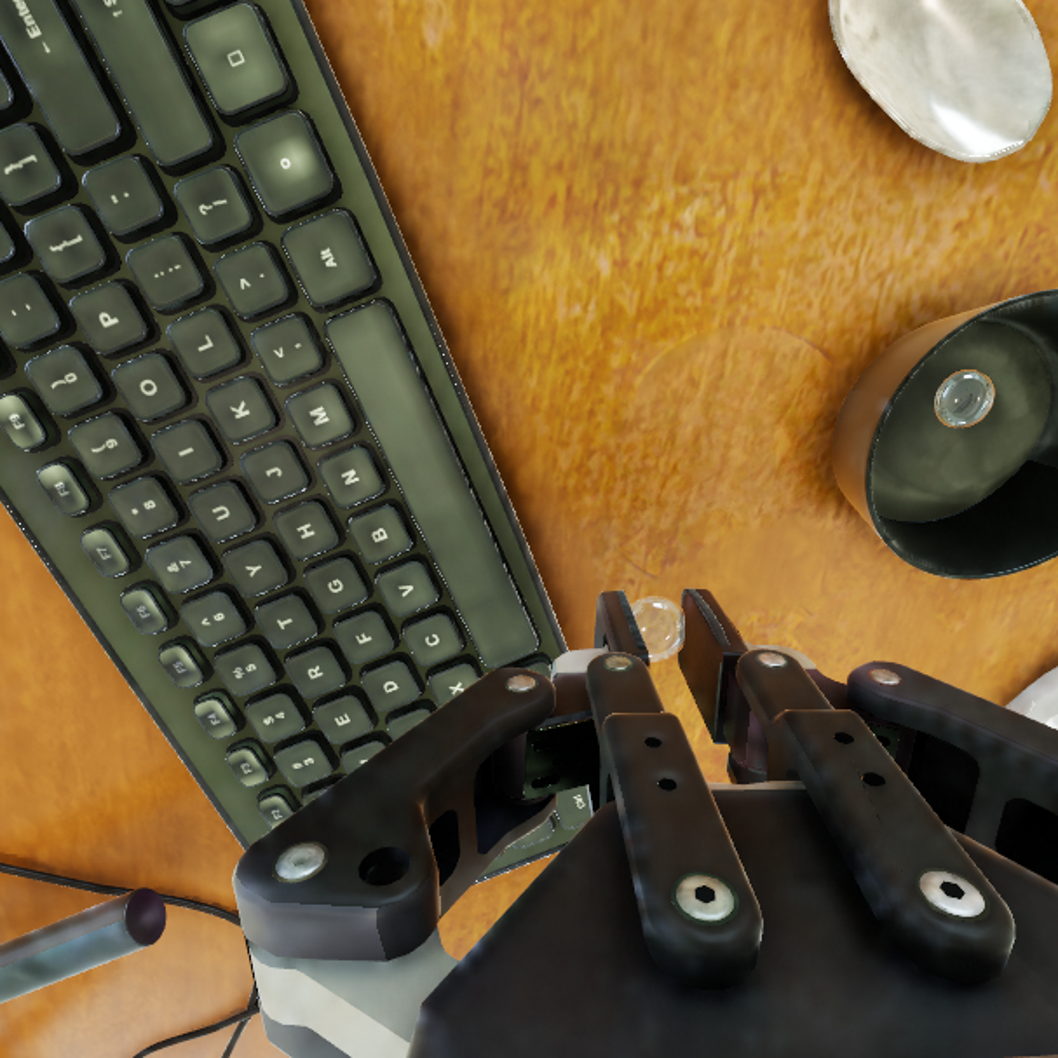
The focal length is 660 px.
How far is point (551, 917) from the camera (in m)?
0.073
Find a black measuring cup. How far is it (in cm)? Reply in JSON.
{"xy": [990, 501], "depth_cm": 22.2}
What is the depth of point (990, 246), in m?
0.200
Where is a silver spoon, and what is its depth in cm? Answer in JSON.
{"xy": [957, 39], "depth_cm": 17.6}
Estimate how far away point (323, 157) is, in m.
0.169
